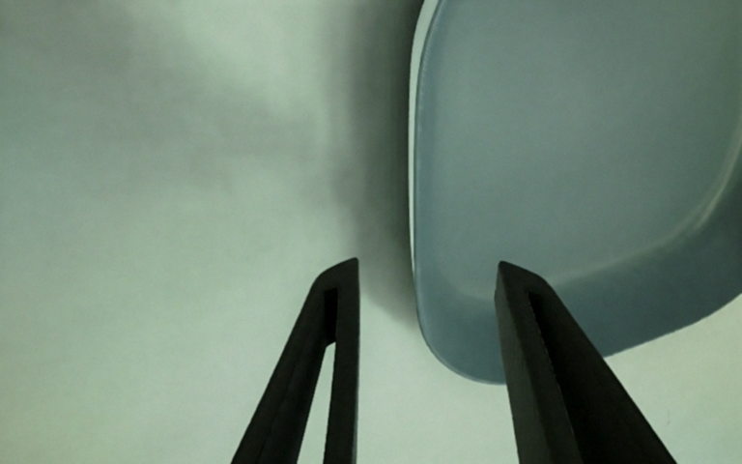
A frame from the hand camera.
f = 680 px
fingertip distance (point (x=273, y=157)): 48 mm
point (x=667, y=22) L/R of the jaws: right
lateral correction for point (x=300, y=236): left: 28 mm
